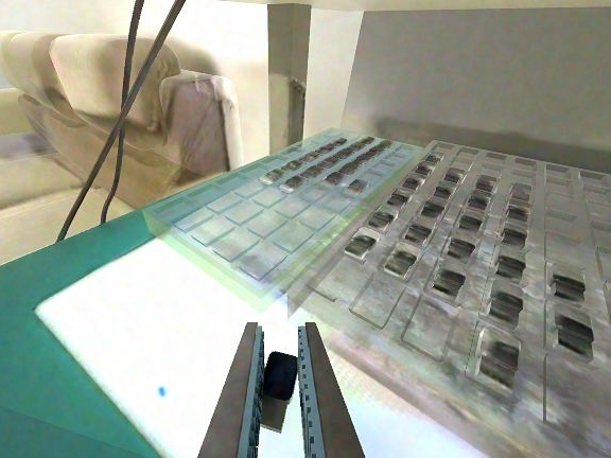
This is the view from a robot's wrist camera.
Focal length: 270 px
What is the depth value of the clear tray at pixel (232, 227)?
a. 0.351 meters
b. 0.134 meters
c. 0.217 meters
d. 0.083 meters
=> c
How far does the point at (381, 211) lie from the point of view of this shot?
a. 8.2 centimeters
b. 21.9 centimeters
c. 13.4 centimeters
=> b
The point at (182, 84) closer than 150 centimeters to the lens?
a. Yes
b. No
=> a
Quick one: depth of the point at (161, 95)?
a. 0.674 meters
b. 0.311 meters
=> a
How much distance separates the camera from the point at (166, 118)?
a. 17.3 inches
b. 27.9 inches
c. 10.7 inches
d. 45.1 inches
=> b
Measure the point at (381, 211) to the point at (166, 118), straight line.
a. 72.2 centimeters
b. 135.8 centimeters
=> a
